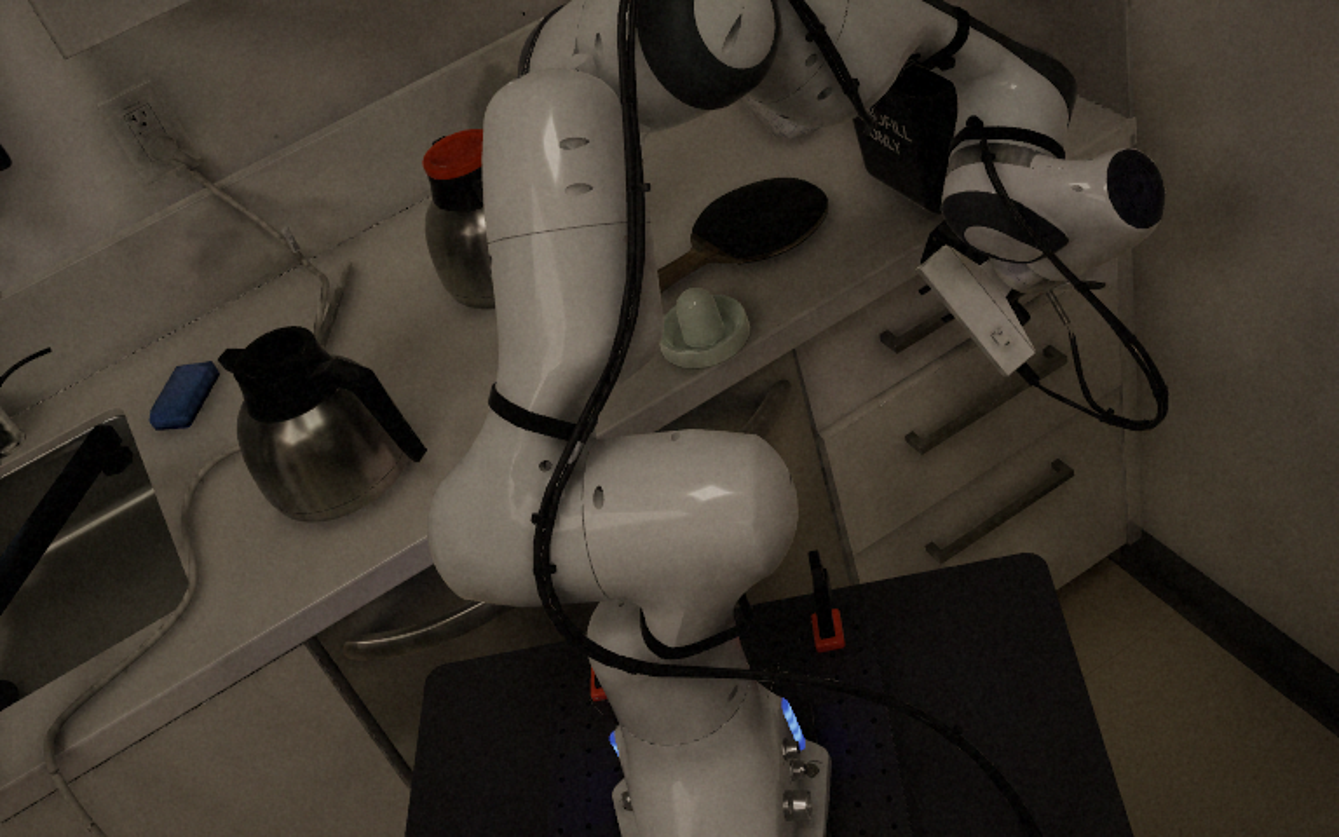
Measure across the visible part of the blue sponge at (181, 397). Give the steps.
Actual span: about 10.1 cm
Edge pixels: (163, 430), (202, 362)
Span in pixels = sqrt((202 - 163)^2 + (430 - 362)^2) = 78 px
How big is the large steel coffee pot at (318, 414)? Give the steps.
Actual span: about 16.4 cm
Edge pixels: (282, 379), (367, 505)
Span in pixels = sqrt((367 - 282)^2 + (505 - 379)^2) = 152 px
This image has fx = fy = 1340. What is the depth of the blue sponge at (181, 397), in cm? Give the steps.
Depth = focal length * actual span / span in pixels = 1340 * 10.1 / 78 = 173.5 cm
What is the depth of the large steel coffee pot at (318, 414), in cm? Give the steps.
Depth = focal length * actual span / span in pixels = 1340 * 16.4 / 152 = 144.6 cm
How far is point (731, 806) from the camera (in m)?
1.00
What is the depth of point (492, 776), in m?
1.22
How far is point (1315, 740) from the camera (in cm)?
187.6
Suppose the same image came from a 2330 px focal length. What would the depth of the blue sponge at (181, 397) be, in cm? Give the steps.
Depth = focal length * actual span / span in pixels = 2330 * 10.1 / 78 = 301.7 cm
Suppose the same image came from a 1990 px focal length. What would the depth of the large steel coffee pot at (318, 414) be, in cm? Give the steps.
Depth = focal length * actual span / span in pixels = 1990 * 16.4 / 152 = 214.7 cm
